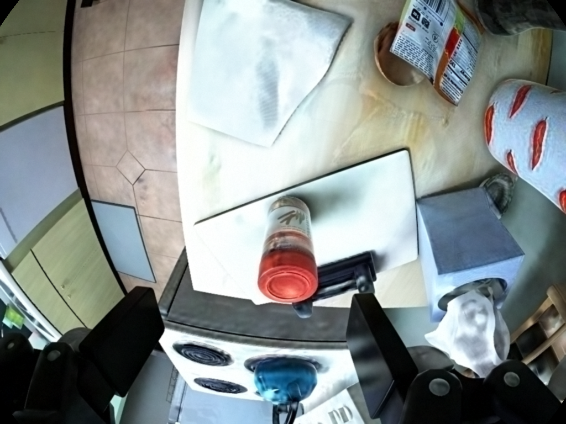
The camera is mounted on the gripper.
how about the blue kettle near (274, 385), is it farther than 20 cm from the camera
Yes

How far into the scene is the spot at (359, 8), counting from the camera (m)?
The camera is 0.166 m from the spot at (359, 8).

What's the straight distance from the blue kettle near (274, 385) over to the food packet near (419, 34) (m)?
Close to 0.716 m.

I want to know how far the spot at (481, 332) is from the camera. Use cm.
15.2 cm.

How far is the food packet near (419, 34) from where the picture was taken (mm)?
Depth: 143 mm.

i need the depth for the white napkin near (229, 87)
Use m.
Depth: 0.212 m.

